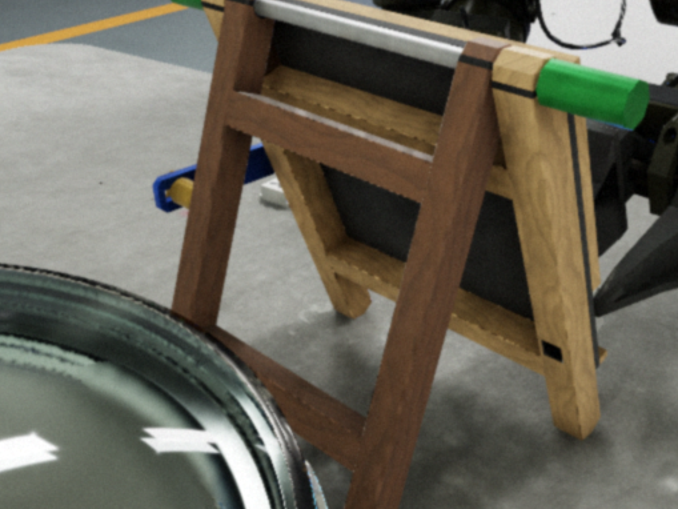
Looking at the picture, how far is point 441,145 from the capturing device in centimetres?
27.4

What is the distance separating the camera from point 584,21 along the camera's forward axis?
3.406ft

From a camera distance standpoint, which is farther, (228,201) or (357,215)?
(357,215)

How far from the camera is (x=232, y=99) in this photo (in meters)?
0.35

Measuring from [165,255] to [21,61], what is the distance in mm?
482

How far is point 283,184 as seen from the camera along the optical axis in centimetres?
42.0

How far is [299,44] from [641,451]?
0.760 ft

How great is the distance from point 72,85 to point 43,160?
7.51 inches

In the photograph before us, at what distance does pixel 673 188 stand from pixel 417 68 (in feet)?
0.49

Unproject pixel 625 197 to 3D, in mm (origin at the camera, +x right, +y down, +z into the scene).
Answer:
(140, -28, 400)

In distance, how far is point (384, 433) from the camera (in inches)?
11.57

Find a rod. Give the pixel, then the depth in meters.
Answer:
[613,100], 0.233 meters

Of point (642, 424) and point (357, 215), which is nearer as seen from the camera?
point (642, 424)

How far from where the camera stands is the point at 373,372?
428 millimetres

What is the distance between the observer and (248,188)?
635 mm

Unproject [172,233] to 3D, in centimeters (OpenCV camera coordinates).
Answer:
(-10.7, -1.2, 57.3)

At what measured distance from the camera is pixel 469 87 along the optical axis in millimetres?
266
